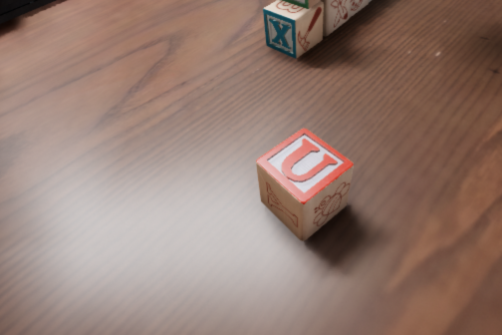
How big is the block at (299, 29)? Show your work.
Actual size ≈ 4.1 cm
Edge pixels: (264, 28), (322, 30)
Size in pixels = sqrt((322 - 264)^2 + (30 - 28)^2) = 58 px
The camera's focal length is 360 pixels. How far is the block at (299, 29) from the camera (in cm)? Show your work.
Depth = focal length * actual size / size in pixels = 360 * 4.1 / 58 = 25.4 cm
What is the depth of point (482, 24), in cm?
26.1
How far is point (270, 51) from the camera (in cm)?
26.4
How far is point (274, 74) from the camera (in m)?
0.24
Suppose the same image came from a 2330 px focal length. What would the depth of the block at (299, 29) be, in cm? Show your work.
Depth = focal length * actual size / size in pixels = 2330 * 4.1 / 58 = 164.7 cm
